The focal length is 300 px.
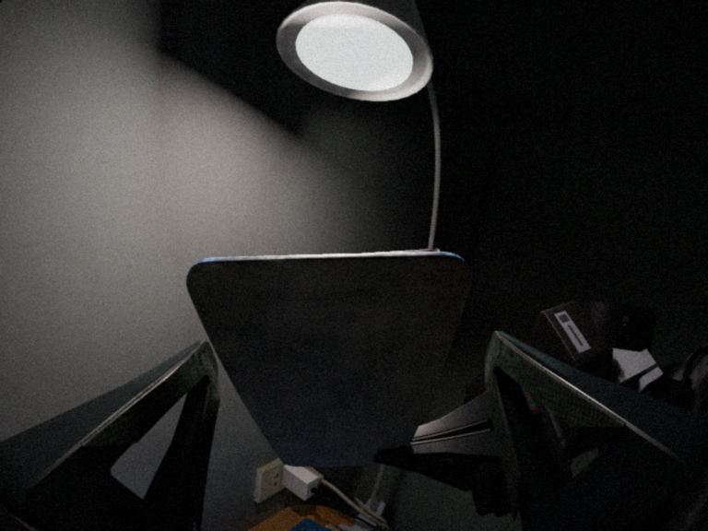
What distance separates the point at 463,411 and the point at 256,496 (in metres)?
0.331

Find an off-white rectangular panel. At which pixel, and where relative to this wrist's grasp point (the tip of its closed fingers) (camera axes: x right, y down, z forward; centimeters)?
(265,477), offset (-11.1, 24.1, 21.6)

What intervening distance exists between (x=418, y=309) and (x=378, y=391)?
0.041 metres

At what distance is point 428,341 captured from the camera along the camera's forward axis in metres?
0.085

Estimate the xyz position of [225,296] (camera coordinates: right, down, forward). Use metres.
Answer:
(-0.032, 0.008, 0.070)

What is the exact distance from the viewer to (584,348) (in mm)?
103

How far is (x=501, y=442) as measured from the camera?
7.8 centimetres

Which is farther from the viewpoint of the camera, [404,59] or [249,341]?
[404,59]

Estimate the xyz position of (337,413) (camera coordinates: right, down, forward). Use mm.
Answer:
(-6, 58, 109)

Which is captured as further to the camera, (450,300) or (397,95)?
(397,95)

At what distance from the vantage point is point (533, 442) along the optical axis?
7.2 centimetres

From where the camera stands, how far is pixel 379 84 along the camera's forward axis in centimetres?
16.7

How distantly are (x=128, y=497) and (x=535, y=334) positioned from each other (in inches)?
6.90

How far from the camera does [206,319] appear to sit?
7.5cm

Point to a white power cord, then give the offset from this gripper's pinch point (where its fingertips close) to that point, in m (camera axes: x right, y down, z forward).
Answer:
(334, 489), offset (-0.026, 0.276, 0.243)

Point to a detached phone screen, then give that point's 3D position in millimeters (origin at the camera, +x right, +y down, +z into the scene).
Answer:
(348, 366), at (-2, 31, 90)

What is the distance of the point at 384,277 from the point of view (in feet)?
0.229

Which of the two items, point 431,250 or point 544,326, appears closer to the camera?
point 431,250

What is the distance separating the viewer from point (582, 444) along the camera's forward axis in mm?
143

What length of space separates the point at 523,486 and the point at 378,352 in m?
0.064

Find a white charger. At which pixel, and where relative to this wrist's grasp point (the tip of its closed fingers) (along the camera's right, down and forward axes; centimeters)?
(295, 478), offset (-7.5, 24.9, 23.0)
